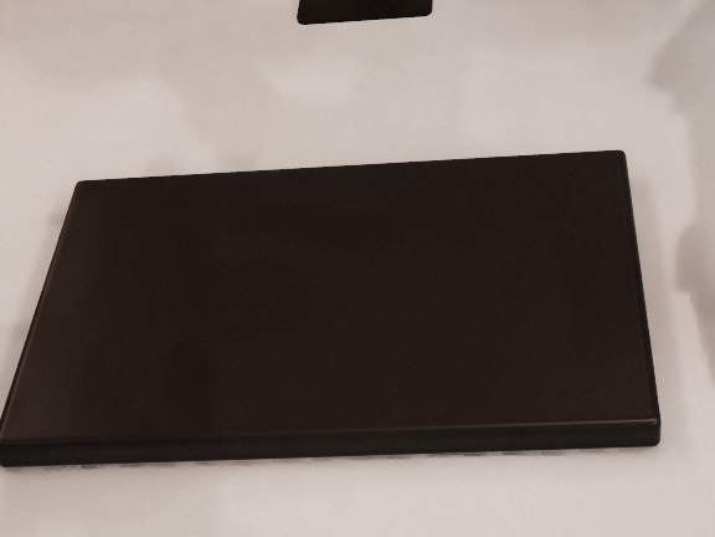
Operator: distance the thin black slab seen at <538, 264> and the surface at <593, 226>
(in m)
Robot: 0.050
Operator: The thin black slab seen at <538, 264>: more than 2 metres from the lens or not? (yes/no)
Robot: no
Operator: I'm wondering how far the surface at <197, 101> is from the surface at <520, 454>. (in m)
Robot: 0.449
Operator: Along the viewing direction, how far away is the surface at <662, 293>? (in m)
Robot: 0.975
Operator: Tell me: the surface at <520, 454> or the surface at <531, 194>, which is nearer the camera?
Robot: surface at <520, 454>
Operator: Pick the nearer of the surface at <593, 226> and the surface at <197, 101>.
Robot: surface at <593, 226>
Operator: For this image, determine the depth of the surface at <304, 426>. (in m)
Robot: 0.887
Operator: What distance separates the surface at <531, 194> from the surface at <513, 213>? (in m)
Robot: 0.023
